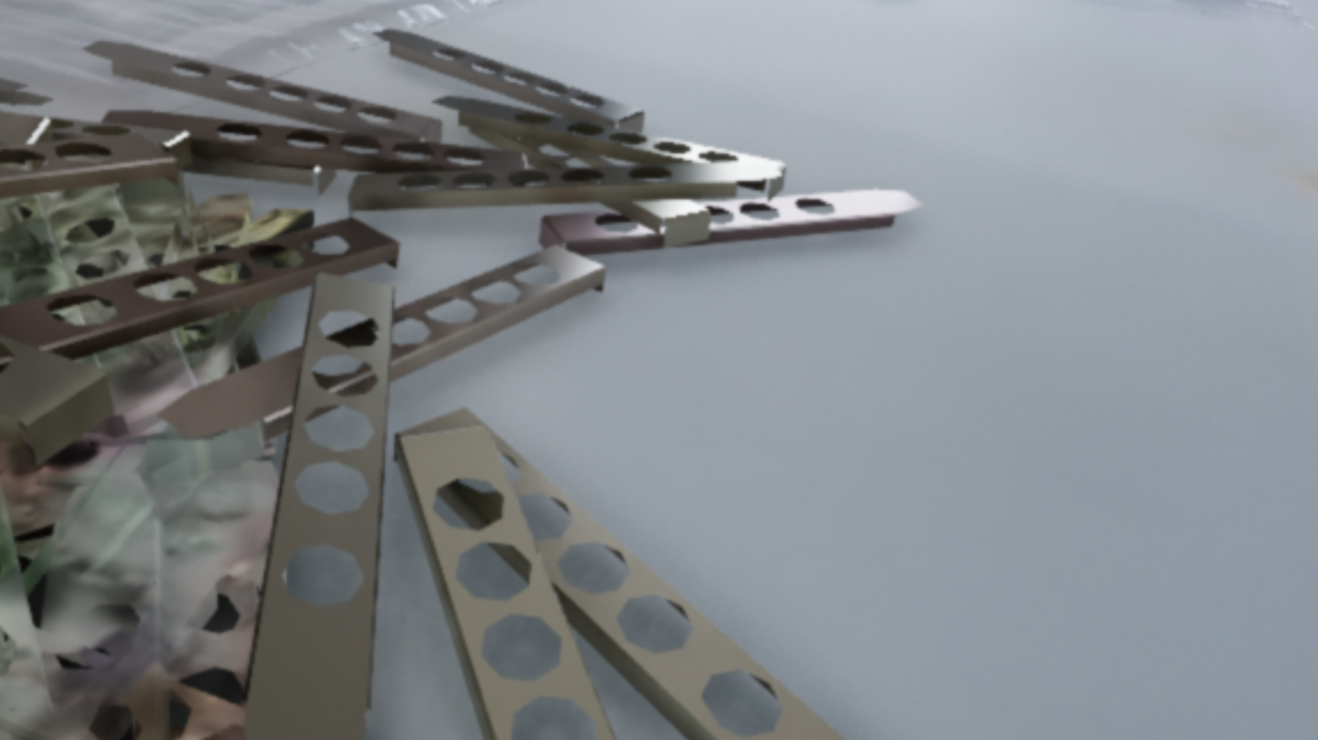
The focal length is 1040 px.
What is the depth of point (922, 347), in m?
0.262
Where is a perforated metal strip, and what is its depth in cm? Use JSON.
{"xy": [315, 676], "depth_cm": 14.4}
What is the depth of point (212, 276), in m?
0.242
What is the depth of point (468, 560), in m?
0.184
